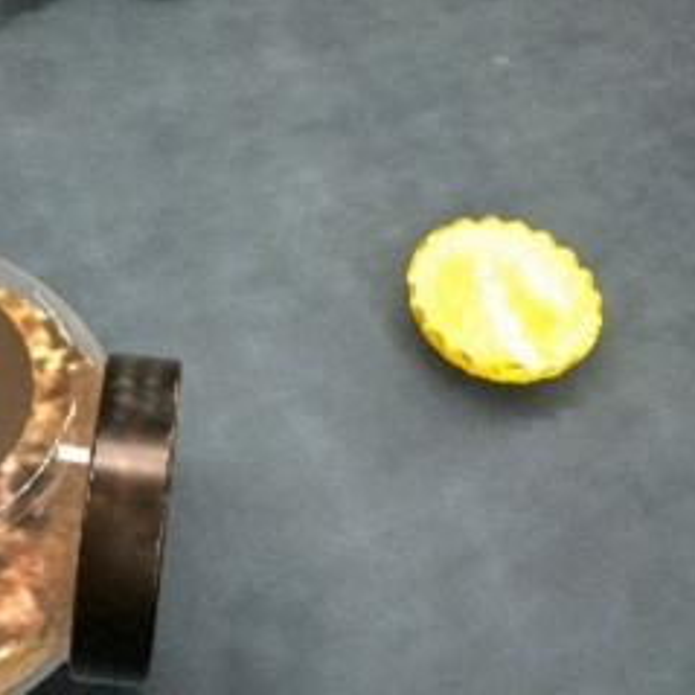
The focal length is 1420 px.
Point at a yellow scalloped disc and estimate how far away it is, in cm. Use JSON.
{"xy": [513, 332], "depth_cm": 36.6}
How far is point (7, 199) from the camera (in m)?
0.374
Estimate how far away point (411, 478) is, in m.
0.338
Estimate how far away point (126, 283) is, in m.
0.362
